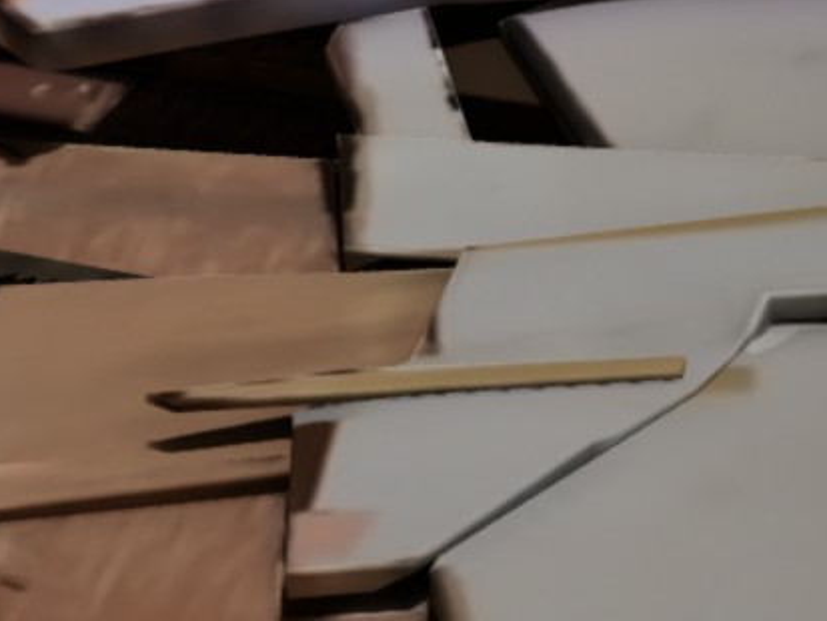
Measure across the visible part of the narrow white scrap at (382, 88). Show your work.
Real size ≈ 2.1 cm
Endpoints: (342, 101), (446, 68)
Size in the image = sqrt((446 - 342)^2 + (101 - 68)^2) = 109 px
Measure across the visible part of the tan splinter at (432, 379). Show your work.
Real size ≈ 8.6 cm
Endpoints: (146, 400), (686, 361)
Size in the image = sqrt((686 - 146)^2 + (400 - 361)^2) = 541 px
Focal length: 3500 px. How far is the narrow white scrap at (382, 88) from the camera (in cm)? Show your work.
Depth = focal length * real size / size in the image = 3500 * 2.1 / 109 = 67.4 cm
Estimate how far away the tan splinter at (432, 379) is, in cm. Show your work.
Depth = focal length * real size / size in the image = 3500 * 8.6 / 541 = 55.6 cm
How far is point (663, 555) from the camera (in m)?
0.512
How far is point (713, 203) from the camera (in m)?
0.590
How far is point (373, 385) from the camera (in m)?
0.553
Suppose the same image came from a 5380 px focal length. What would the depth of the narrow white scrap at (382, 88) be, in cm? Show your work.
Depth = focal length * real size / size in the image = 5380 * 2.1 / 109 = 103.7 cm
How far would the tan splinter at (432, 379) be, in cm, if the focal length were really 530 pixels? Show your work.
Depth = focal length * real size / size in the image = 530 * 8.6 / 541 = 8.4 cm
